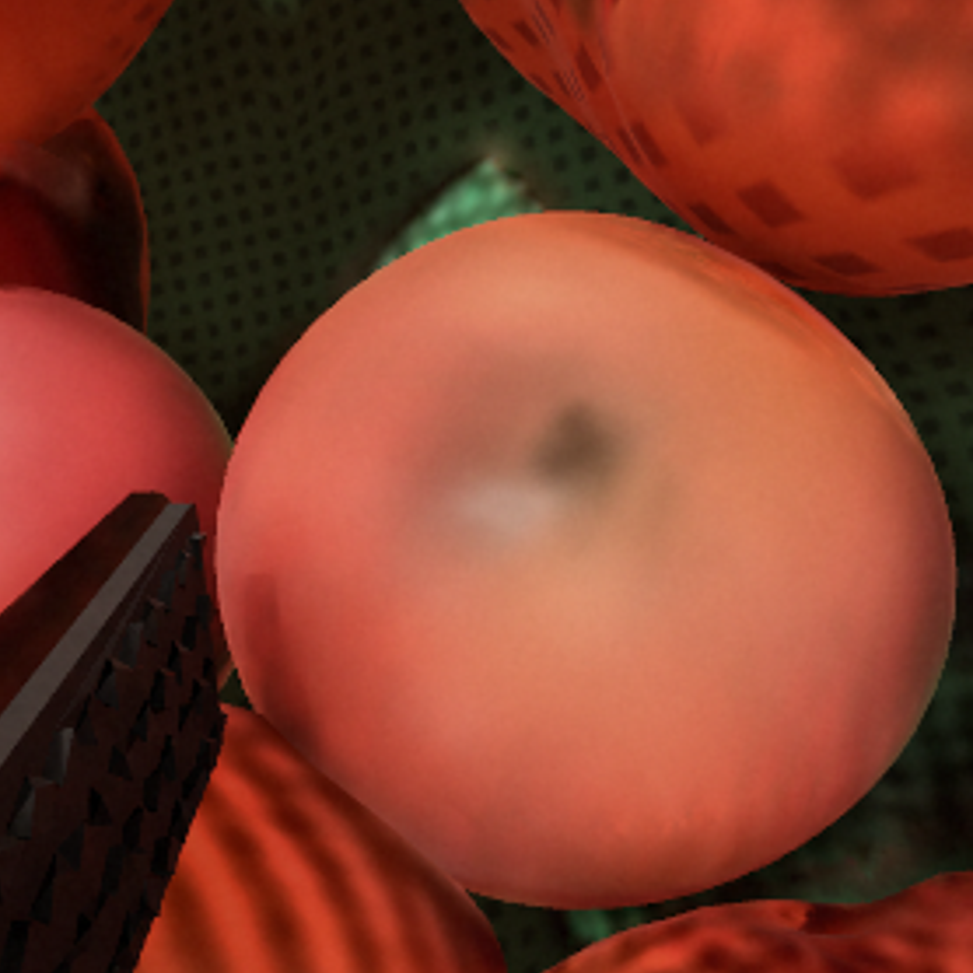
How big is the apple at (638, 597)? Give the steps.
True size ≈ 7.4 cm
Edges: (308, 329), (872, 787)
Apparent size = √((872 - 308)² + (787 - 329)²) = 727 px
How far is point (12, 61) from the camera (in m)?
0.119
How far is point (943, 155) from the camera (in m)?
0.072
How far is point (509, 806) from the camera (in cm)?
8.5
